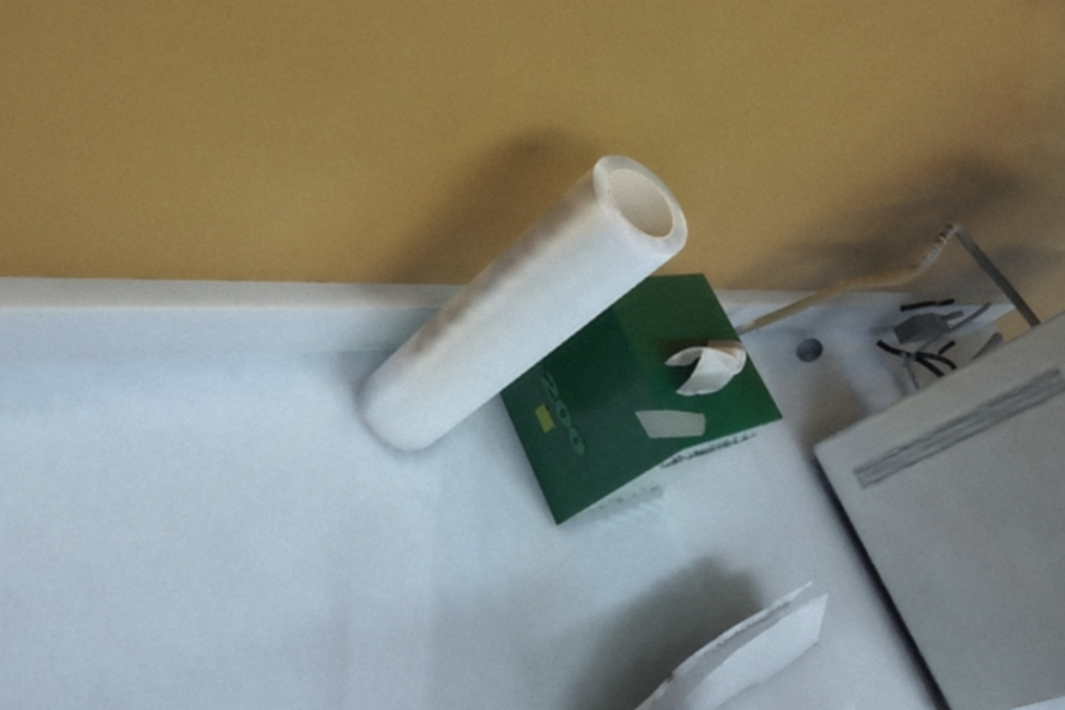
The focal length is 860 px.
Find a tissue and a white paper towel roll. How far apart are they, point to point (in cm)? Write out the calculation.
Tissue: at (728, 358), depth ~ 49.6 cm
White paper towel roll: at (472, 357), depth ~ 44.2 cm
Gap across the image ~ 14.3 cm
Depth gap = 49.6 - 44.2 = 5.4 cm
Total distance = sqrt(gap across the image**2 + depth gap**2) = sqrt(14.3**2 + 5.4**2) = 15.3 cm
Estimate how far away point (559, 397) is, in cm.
54.2
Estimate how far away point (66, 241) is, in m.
0.366
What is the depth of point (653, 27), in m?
0.387
